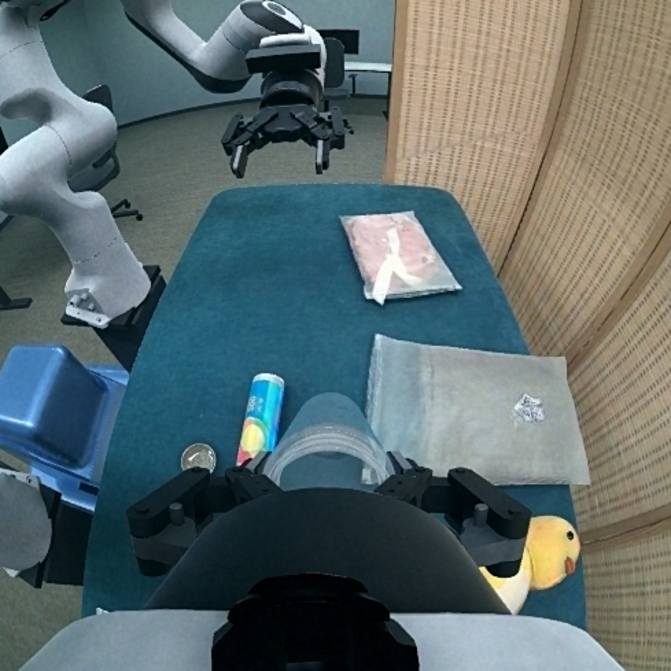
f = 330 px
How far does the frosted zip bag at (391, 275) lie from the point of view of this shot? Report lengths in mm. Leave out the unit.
605
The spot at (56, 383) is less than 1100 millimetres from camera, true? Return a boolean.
true
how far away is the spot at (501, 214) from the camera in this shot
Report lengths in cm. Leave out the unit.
97.6
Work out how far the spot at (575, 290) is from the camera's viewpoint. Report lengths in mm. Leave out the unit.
747
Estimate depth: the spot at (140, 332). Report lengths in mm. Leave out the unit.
588
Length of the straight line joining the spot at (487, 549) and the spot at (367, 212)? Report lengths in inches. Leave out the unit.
31.4
